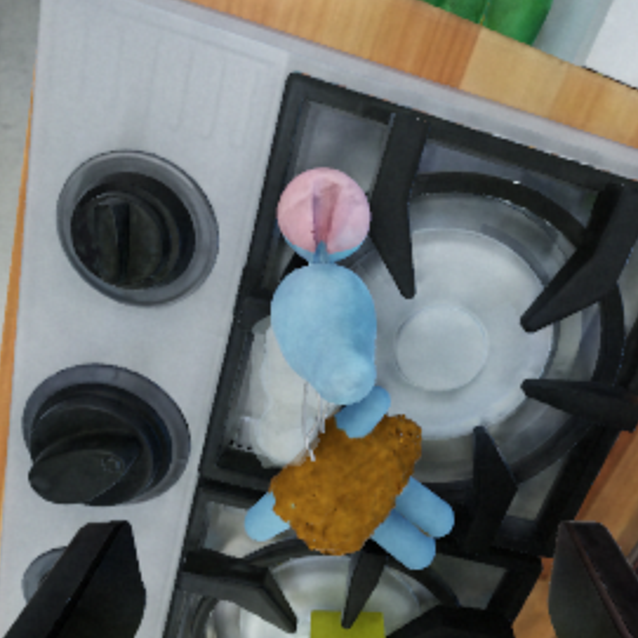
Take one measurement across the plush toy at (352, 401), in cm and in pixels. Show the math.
Real size ≈ 10.1 cm
Opposite edges: (348, 552), (360, 188)
Apparent size = √((360 − 348)² + (552 − 188)²) = 364 px
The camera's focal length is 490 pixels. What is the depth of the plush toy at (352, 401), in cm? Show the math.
Depth = focal length × real size ÷ apparent size = 490 × 10.1 ÷ 364 = 13.6 cm
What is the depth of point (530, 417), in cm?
18.1
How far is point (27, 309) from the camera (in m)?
0.166
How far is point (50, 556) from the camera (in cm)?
19.8
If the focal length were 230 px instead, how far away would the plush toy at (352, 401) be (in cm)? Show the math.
Depth = focal length × real size ÷ apparent size = 230 × 10.1 ÷ 364 = 6.4 cm
